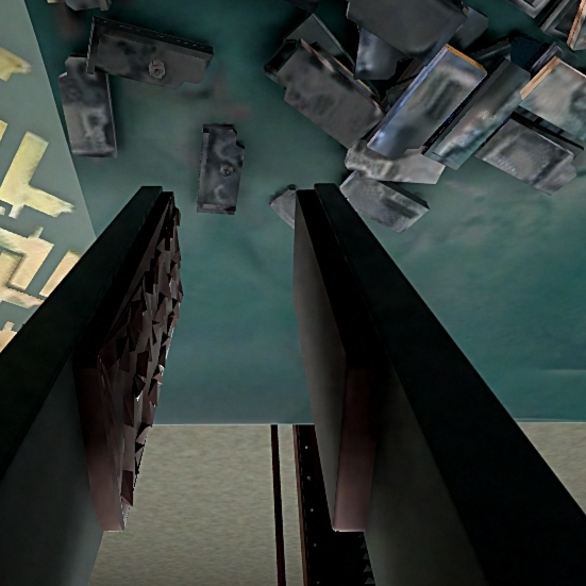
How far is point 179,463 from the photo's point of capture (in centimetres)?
193.5

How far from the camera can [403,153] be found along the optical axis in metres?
0.119

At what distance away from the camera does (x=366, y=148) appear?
117 mm

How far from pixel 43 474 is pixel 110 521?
16 millimetres

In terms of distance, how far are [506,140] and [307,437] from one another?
640 mm

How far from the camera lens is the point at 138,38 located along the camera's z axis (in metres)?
0.097

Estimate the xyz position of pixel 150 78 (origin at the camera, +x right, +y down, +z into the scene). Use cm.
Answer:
(-2.7, -3.9, 10.4)

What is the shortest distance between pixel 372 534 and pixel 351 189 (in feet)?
0.296

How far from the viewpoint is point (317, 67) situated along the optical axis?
3.94 inches

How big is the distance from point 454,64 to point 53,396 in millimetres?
90

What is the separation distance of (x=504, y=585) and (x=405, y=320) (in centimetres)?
2.6

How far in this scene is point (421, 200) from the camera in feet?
0.443

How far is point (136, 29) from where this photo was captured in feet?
0.320

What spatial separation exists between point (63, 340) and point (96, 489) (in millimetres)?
14

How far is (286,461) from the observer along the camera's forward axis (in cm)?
196.4

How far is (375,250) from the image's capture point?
0.065 m

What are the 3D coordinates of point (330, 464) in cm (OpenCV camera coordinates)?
(0.3, 1.6, 5.4)

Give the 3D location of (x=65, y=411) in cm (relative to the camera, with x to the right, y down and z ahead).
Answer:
(-1.7, 0.9, 4.1)
